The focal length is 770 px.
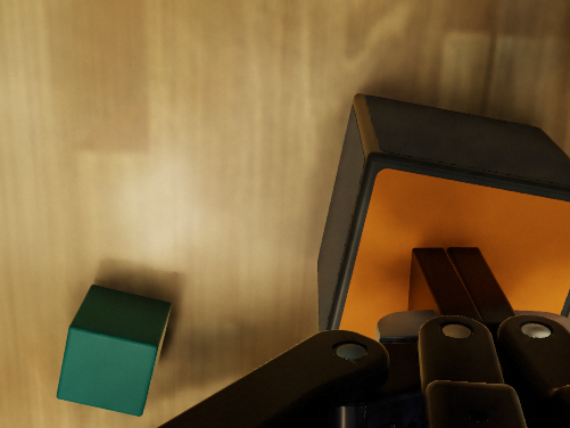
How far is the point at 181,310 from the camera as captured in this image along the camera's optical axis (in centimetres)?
24.0

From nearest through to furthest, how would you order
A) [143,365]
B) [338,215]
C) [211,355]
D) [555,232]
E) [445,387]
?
[445,387] → [555,232] → [338,215] → [143,365] → [211,355]

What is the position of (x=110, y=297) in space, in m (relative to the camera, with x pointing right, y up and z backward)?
(-0.052, -0.025, -0.231)

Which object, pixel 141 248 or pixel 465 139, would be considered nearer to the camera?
pixel 465 139

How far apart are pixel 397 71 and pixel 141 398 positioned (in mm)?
117

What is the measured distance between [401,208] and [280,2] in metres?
0.07

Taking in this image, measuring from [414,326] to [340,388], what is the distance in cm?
3.3

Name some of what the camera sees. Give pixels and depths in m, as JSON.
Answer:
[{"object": "small green cube", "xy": [129, 360], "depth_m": 0.216}]

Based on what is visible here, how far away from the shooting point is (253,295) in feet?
0.78

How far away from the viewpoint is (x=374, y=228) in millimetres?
167

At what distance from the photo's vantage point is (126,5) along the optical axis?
0.20 meters

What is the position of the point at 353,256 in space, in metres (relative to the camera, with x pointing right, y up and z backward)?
(0.015, -0.009, -0.170)

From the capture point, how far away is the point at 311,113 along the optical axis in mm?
214

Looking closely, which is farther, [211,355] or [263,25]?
[211,355]

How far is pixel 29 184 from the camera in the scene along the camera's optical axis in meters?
0.22

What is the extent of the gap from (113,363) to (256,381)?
0.12 metres

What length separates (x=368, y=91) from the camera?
211 millimetres

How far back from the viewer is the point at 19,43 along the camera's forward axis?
0.682ft
